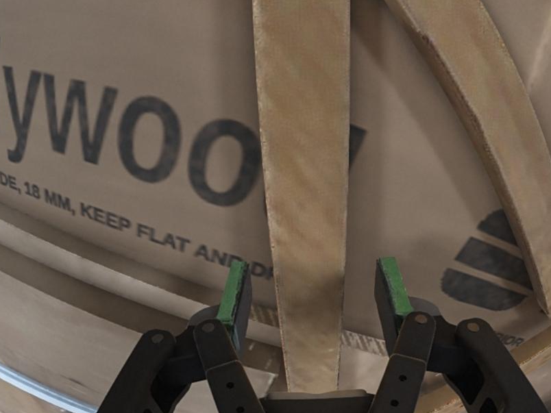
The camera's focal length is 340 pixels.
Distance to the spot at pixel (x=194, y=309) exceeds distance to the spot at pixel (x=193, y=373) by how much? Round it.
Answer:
4 inches
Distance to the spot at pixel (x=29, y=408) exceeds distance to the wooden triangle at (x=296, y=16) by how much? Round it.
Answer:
13 inches
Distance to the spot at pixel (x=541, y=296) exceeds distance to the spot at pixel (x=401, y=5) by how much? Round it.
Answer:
2 inches
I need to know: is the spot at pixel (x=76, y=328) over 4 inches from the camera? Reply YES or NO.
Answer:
YES
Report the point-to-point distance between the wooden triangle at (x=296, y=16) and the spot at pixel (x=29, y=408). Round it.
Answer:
27 inches
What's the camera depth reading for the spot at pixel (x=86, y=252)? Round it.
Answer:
8 inches
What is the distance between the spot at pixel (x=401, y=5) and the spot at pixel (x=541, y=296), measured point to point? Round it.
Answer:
7 inches
